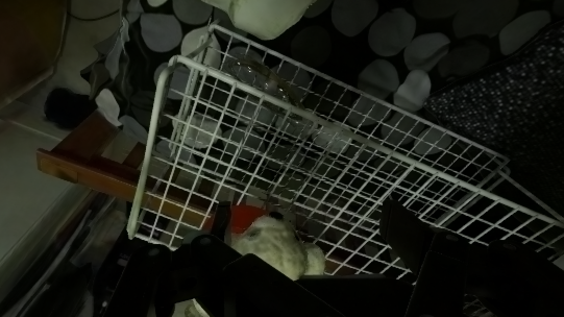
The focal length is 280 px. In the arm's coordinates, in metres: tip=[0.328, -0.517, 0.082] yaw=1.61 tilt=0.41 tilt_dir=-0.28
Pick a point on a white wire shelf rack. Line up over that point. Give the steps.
White wire shelf rack: pixel (266, 49)
Spot straight below the gripper: (300, 115)
Offset right in the picture ~ -0.048 m
Offset up in the picture ~ -0.002 m
Picture right, in the arm's axes = (cos(yaw), sin(yaw)) = (cos(1.61), sin(1.61)) = (-0.039, 0.999)
Picture up, in the arm's axes = (-sin(yaw), cos(yaw)) = (-0.999, -0.039)
Move = offset right * picture right + offset up * picture up = -0.048 * (-0.039, 0.999) + (-0.002) * (-0.999, -0.039) = (0.004, -0.048) m
New position = tip + move = (0.328, -0.517) + (0.004, -0.048) = (0.332, -0.565) m
Distance to move = sqrt(0.004**2 + (-0.048)**2) = 0.048 m
Lined up already (within 0.02 m)? 0.048 >= 0.02, so no
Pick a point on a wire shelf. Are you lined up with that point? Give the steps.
Wire shelf: pixel (161, 90)
Spot straight below the gripper: (300, 115)
Offset right in the picture ~ -0.119 m
Offset up in the picture ~ 0.026 m
Picture right, in the arm's axes = (cos(yaw), sin(yaw)) = (cos(1.61), sin(1.61)) = (-0.039, 0.999)
Picture up, in the arm's axes = (-sin(yaw), cos(yaw)) = (-0.999, -0.039)
Move = offset right * picture right + offset up * picture up = -0.119 * (-0.039, 0.999) + 0.026 * (-0.999, -0.039) = (-0.021, -0.120) m
New position = tip + move = (0.328, -0.517) + (-0.021, -0.120) = (0.307, -0.637) m
Distance to move = sqrt((-0.021)**2 + (-0.120)**2) = 0.122 m
Lined up (within 0.02 m)? 0.122 >= 0.02, so no
